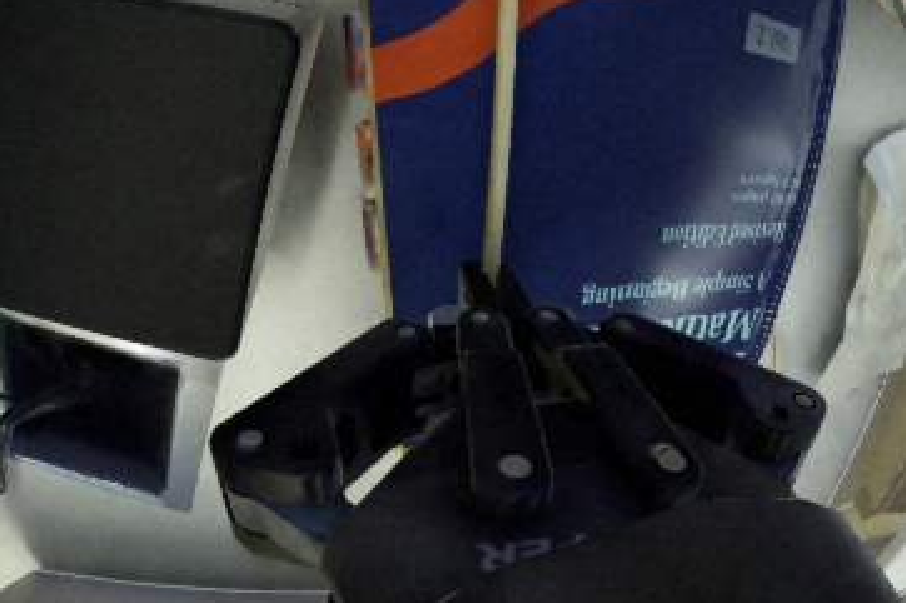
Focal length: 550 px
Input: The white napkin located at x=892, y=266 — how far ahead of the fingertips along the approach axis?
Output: about 5.8cm
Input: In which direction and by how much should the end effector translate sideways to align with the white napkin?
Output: right: 27.7cm
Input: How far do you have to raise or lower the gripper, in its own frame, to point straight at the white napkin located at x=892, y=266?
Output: down: 1.2cm
